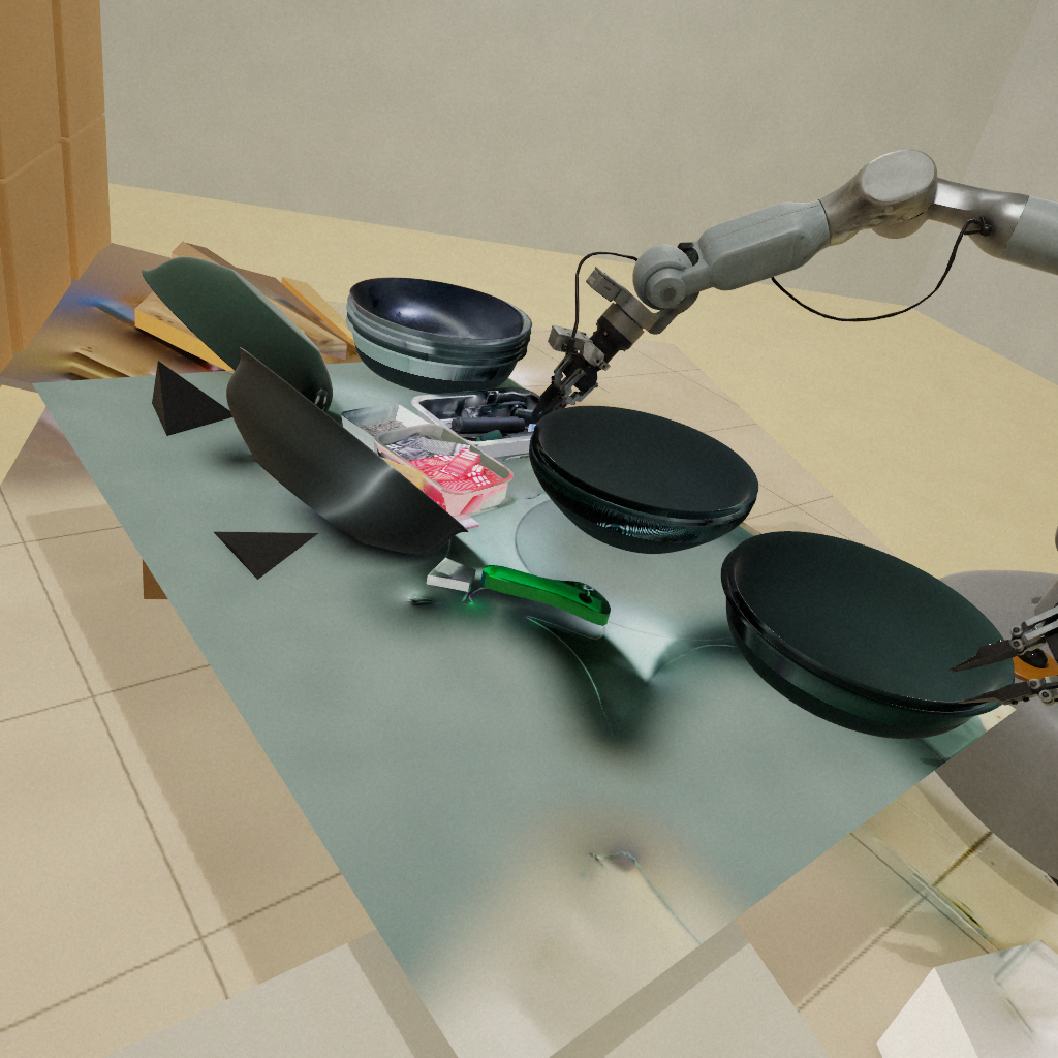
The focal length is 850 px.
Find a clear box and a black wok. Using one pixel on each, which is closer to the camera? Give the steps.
Clear box: pixel (453, 504), depth ~ 113.4 cm
Black wok: pixel (351, 485), depth ~ 87.2 cm
Compare the depths: 87.2 < 113.4
Closer to the camera: black wok
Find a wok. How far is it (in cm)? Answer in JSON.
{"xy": [811, 696], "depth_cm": 87.4}
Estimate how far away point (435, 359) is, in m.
1.396
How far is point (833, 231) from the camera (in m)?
1.247
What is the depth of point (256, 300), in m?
1.135
